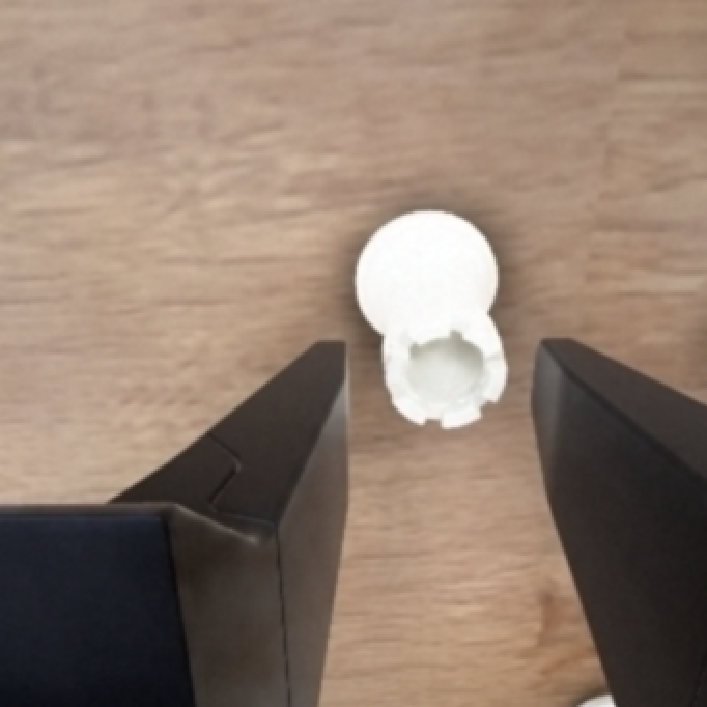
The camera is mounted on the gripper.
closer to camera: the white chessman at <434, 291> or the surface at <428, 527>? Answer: The white chessman at <434, 291> is the nearer one.
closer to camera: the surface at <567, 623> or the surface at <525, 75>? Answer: The surface at <525, 75> is the nearer one.
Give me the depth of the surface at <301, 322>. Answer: About 0.15 metres from the camera.
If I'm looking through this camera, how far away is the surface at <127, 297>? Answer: Roughly 0.15 metres.
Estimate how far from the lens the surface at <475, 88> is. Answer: 0.13 metres, roughly.
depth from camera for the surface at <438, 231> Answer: Close to 0.13 metres.
